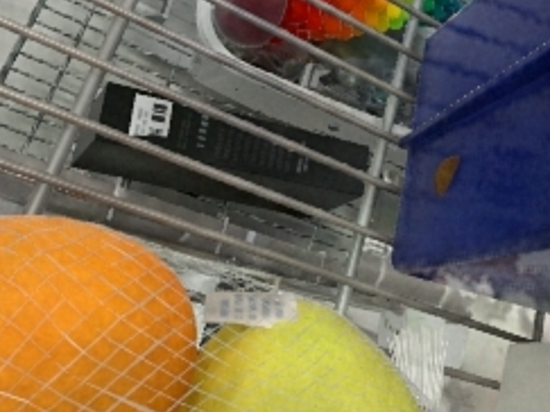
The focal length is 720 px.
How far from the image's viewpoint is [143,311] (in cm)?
17.9

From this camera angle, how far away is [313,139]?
0.791 meters

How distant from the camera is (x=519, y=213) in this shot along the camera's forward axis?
0.635 ft

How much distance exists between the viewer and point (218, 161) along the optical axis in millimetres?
752

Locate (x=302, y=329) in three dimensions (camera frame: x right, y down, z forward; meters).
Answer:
(0.009, 0.032, 0.199)

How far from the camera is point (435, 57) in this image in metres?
0.276

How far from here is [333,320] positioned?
0.680ft

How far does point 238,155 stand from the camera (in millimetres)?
760

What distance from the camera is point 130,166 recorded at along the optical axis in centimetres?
79.5

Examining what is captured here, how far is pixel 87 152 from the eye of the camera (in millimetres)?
766
